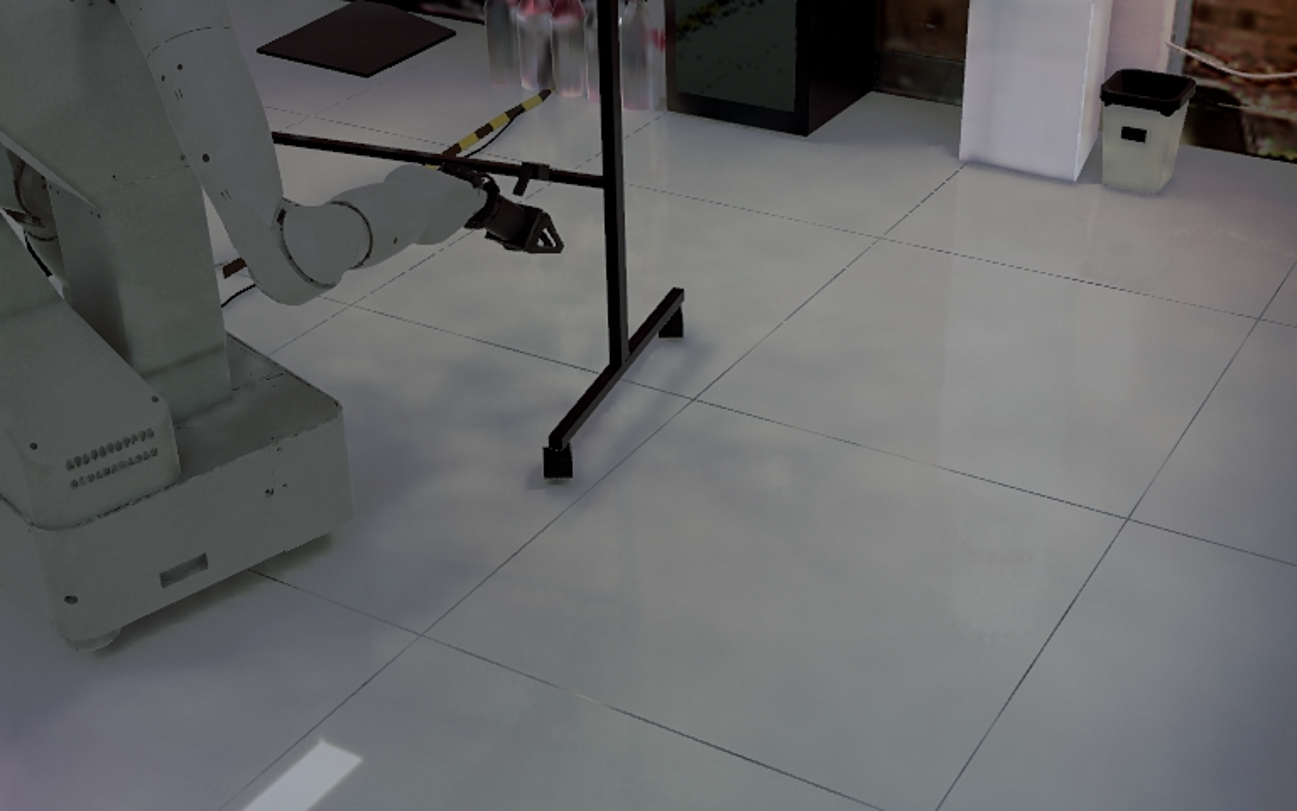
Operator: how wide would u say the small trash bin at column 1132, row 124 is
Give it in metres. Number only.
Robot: 0.18
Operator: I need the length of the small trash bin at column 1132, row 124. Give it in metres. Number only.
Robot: 0.28
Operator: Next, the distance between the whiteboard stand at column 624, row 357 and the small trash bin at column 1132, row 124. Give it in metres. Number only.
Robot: 1.45
